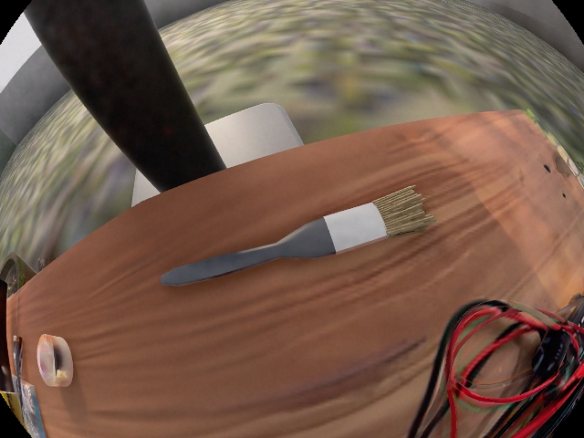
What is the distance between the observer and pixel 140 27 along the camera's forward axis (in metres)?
0.15

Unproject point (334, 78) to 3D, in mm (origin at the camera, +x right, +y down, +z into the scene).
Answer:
(227, -750, 1087)

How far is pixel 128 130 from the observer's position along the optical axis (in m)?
0.22

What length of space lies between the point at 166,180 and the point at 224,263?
0.805 feet

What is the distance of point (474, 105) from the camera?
2.826 feet

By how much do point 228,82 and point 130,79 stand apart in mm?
1283

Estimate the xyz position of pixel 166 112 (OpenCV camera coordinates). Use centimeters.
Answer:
(-15.4, -13.1, 23.9)

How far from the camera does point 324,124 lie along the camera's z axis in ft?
2.99

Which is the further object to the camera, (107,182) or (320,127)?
(107,182)

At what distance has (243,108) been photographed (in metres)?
1.06

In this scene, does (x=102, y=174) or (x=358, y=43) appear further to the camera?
(x=358, y=43)

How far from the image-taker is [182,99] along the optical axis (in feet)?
0.84

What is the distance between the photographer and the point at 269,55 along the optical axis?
1.36m

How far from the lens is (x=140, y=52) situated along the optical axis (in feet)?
0.55

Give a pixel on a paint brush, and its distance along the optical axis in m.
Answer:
(380, 225), 0.130 m

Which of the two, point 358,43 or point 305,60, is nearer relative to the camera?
point 305,60

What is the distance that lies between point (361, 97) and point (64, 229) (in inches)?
73.07

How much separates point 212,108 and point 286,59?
611 mm
